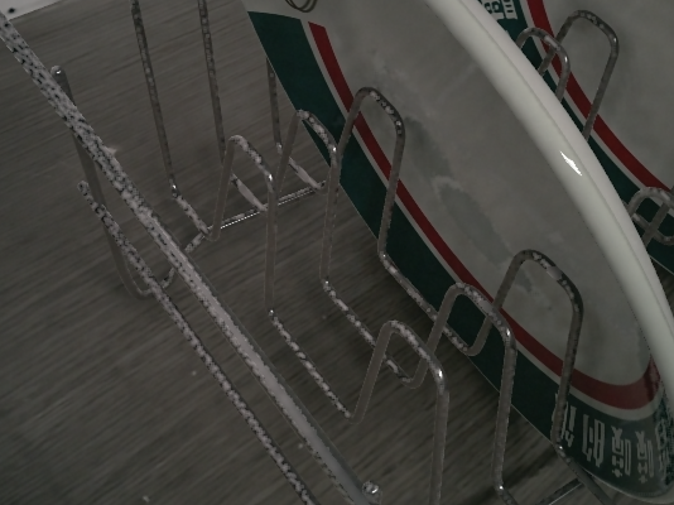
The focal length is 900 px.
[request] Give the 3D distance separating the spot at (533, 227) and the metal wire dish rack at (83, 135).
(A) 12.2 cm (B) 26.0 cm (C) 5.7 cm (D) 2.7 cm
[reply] A
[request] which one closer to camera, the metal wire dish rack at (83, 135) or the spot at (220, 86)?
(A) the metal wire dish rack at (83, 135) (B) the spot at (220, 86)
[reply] A
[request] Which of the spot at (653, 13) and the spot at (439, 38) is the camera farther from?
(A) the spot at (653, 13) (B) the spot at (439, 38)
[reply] A
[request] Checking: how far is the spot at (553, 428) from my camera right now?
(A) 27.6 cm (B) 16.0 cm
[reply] A
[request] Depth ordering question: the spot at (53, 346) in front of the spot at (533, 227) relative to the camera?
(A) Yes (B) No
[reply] B
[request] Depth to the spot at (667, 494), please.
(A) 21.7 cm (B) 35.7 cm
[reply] A
